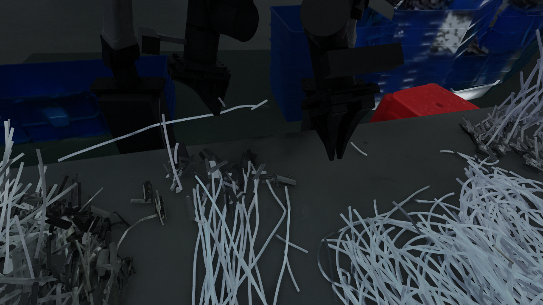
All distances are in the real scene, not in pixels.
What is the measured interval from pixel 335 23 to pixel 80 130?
6.198 ft

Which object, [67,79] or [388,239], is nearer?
[388,239]

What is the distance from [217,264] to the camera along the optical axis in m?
0.45

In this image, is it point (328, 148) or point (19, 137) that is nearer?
point (328, 148)

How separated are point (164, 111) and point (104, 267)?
636 millimetres

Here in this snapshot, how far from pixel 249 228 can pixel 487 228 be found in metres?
0.38

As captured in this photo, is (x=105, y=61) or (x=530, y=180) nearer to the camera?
(x=530, y=180)

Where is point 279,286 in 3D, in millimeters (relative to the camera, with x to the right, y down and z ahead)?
(12, 202, 436)

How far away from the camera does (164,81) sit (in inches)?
33.74

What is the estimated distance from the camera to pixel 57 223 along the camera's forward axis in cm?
41.1

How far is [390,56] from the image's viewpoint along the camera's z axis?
0.33 meters

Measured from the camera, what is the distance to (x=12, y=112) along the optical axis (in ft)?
5.23

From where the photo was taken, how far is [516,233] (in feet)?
1.65

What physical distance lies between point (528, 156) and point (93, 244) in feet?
2.92

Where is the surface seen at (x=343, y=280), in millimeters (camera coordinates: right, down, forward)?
(113, 200, 453)

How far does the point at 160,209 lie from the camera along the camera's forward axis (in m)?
0.50

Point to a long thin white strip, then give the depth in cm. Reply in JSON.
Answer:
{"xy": [116, 139], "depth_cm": 51.3}

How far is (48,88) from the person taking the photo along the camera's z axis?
194.9 centimetres
